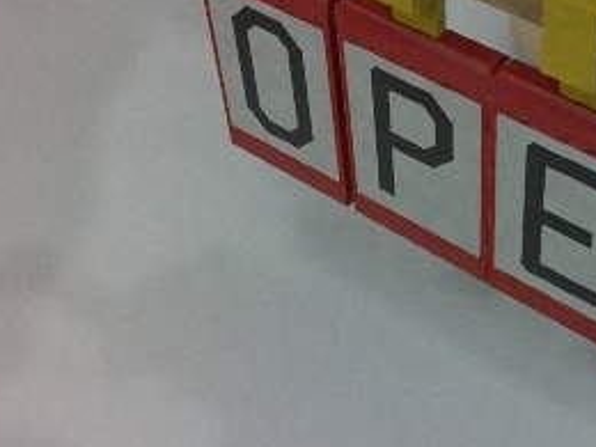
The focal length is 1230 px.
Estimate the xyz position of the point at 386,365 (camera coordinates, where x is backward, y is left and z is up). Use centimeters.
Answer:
(-32.8, -2.4, -3.8)

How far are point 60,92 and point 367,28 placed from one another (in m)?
0.182

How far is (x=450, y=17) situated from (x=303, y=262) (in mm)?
122

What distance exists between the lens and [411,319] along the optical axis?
33.8cm

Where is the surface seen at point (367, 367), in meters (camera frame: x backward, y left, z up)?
(-0.328, -0.019, -0.039)

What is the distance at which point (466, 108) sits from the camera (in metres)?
0.260

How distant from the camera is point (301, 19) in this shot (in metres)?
0.281

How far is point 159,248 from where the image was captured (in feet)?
1.203

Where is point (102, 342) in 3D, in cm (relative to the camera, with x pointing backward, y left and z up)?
(-34.4, 5.4, -3.3)

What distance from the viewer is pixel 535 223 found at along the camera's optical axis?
26.9 centimetres

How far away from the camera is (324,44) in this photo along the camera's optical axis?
0.923 feet

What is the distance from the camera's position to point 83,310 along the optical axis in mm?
353

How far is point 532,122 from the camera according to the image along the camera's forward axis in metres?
0.248

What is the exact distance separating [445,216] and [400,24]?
0.052 m

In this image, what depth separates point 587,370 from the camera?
32.0 centimetres
